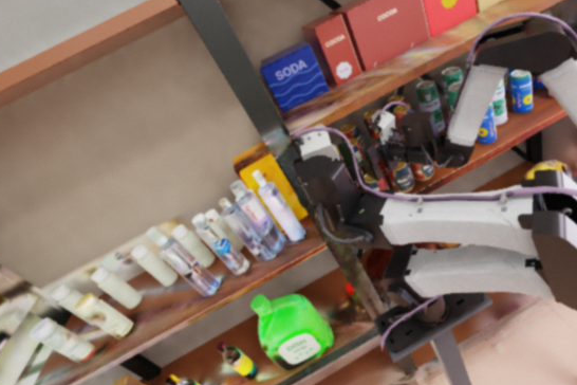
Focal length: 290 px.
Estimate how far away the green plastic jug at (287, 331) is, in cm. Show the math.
Physical span: about 21.8 cm
Edges: (262, 348), (317, 312)
Span in the image = sqrt((317 - 262)^2 + (348 - 312)^2) = 66 px
Depth = focal length * physical span / span in the image = 290 * 21.8 / 66 = 95.8 cm
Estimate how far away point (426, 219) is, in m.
0.365
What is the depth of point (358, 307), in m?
1.168
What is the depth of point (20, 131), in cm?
80.9
